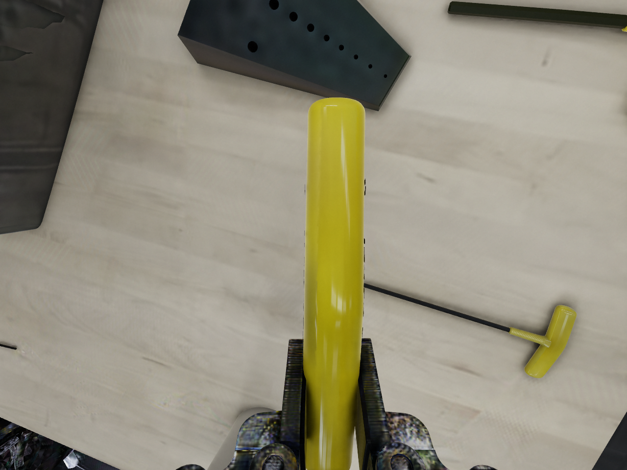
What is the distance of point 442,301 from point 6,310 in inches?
24.95

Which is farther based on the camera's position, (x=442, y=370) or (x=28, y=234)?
(x=28, y=234)

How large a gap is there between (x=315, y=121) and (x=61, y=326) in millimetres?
562

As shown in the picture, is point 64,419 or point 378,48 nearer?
point 378,48

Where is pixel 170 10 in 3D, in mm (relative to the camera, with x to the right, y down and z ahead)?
(-150, -235, 333)

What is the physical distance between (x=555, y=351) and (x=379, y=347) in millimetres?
172

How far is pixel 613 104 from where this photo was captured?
0.27 m

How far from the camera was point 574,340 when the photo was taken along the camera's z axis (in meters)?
0.32

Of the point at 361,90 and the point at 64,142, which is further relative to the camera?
the point at 64,142

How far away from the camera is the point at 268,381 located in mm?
414

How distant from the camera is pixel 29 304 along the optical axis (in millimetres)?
479

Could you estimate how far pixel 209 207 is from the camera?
375 millimetres

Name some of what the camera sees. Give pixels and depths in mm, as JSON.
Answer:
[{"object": "large yellow wrench", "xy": [333, 147], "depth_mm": 89}, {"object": "thin yellow wrench", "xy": [548, 354], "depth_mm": 316}]

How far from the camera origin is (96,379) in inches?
19.02

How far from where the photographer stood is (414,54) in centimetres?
29.4

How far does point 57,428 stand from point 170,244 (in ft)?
1.37

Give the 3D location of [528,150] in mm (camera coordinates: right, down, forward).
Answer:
(197, -78, 291)

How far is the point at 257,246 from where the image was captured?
37.3 cm
